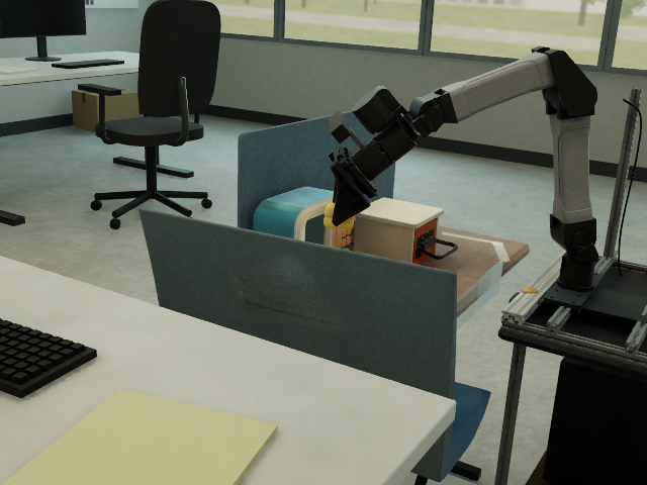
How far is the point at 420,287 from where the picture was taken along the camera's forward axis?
120.7 cm

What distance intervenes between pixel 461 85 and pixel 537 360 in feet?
5.260

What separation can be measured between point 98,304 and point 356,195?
47.5 centimetres

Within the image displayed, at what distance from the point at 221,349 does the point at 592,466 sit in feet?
3.238

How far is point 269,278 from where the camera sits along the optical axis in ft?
4.428

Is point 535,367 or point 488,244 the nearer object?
point 488,244

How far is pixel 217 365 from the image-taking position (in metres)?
1.025

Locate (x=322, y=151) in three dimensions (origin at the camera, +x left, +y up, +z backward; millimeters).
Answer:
(1, 198, -1661)

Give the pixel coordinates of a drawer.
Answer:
(427, 243)

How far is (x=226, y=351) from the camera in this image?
1065mm

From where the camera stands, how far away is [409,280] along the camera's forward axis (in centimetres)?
121.0

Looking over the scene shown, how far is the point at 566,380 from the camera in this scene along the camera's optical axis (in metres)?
1.634

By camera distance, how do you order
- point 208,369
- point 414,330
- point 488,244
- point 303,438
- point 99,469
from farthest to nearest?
point 488,244 → point 414,330 → point 208,369 → point 303,438 → point 99,469

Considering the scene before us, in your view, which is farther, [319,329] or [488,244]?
[488,244]

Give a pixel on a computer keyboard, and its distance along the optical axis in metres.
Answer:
(18, 364), 0.962 metres

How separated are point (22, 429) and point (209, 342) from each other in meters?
0.297

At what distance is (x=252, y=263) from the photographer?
1.353m

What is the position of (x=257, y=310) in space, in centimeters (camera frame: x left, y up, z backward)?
(12.1, -12.5, -139.9)

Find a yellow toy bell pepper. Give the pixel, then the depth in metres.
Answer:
(327, 222), 1.384 metres

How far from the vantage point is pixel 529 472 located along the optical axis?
2.043m
